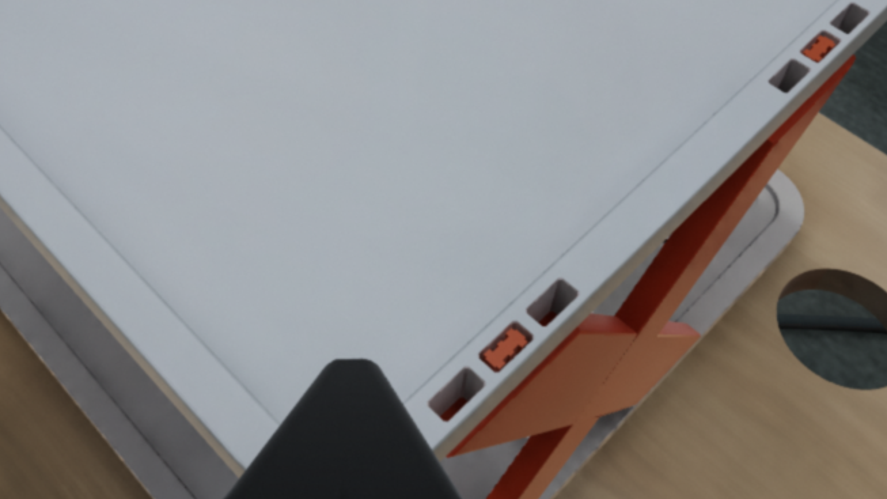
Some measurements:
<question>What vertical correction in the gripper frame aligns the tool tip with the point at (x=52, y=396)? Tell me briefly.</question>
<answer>It's 16.8 cm down.</answer>
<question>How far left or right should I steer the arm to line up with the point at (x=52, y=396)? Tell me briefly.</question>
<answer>Maybe 11.2 cm to the left.</answer>
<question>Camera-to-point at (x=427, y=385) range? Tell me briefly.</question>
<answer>Estimated at 17.7 cm.</answer>
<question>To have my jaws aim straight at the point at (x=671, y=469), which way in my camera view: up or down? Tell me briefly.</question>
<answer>In the picture, down.</answer>
